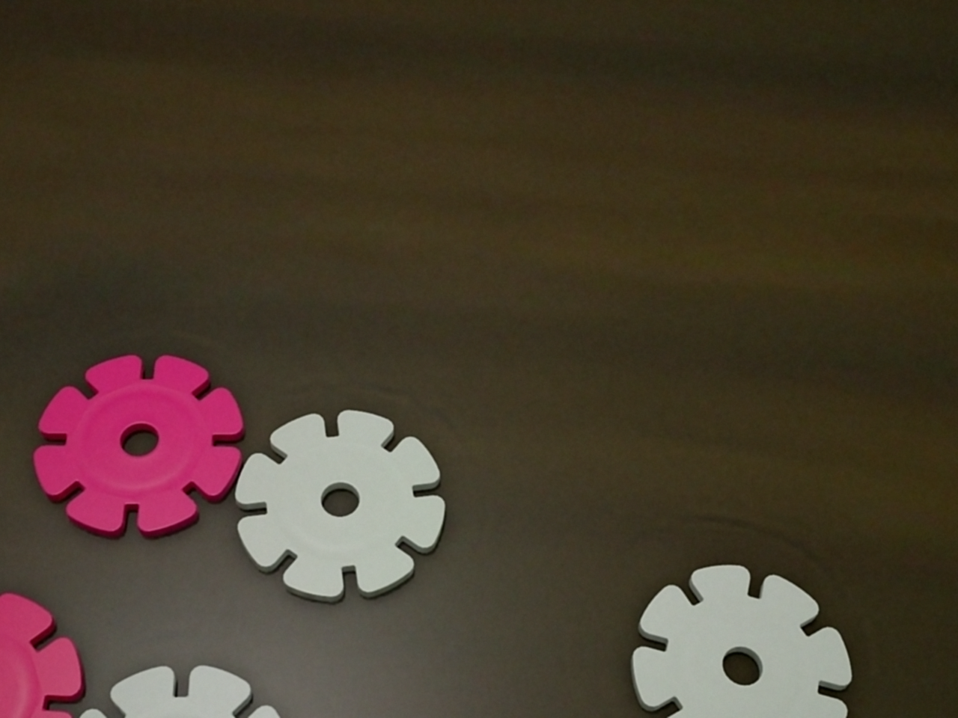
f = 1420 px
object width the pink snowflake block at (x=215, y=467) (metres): 0.03
